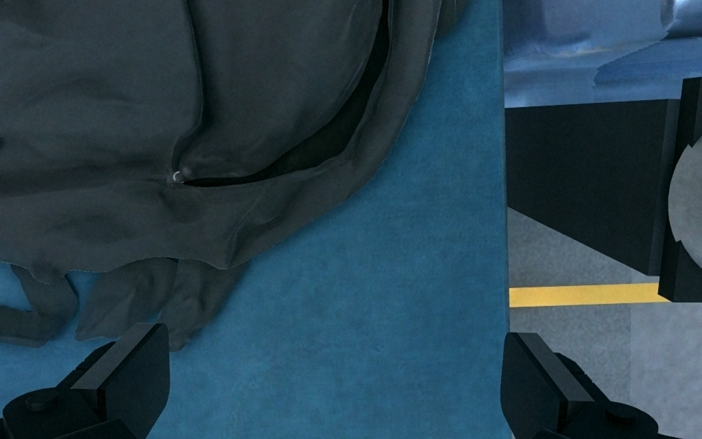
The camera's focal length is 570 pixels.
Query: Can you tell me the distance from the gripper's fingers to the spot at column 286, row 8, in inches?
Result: about 10.9 in
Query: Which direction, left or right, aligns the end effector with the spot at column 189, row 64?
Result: left
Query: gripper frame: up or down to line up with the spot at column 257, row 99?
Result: up
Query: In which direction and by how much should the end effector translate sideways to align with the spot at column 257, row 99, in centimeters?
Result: left: 5.9 cm
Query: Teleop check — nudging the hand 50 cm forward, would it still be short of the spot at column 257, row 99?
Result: no
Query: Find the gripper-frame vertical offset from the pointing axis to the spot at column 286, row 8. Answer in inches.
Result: up: 5.0 in
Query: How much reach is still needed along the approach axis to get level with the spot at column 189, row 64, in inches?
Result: about 10.2 in
